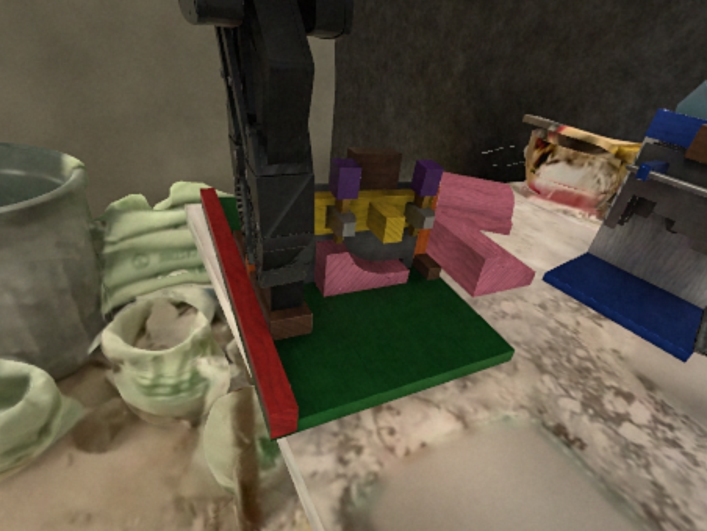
- The open green sack near (x=196, y=373) vs the board near (x=332, y=379), which is nearer the lens? Reply in plain English.
- Between the board near (x=332, y=379) and the open green sack near (x=196, y=373), the nearer to the camera turns out to be the board.
- Point (x=443, y=235) vs point (x=435, y=293), which is nearer the lens? Reply in plain English.
- Between point (x=435, y=293) and point (x=443, y=235), the nearer to the camera turns out to be point (x=435, y=293).
- Point (x=288, y=0) vs point (x=17, y=296), which is nearer the lens? Reply in plain English.
- Between point (x=17, y=296) and point (x=288, y=0), the nearer to the camera turns out to be point (x=288, y=0).
- Point (x=165, y=259) vs point (x=656, y=326), which is nearer the lens? Reply in plain English.
- Between point (x=656, y=326) and point (x=165, y=259), the nearer to the camera turns out to be point (x=656, y=326).
- depth from camera for point (x=163, y=303)
Reply in plain English.
- Point (x=163, y=303) is at a depth of 1.087 m.
- Please give distance of the board near (x=332, y=379) from the open green sack near (x=196, y=373). Reply in plain English.
- The vector from the board near (x=332, y=379) to the open green sack near (x=196, y=373) has a length of 0.905 m.
- How much is the distance from point (x=163, y=303) to point (x=443, y=235)? Reply in plain English.
- Between point (x=163, y=303) and point (x=443, y=235), the distance is 0.955 m.
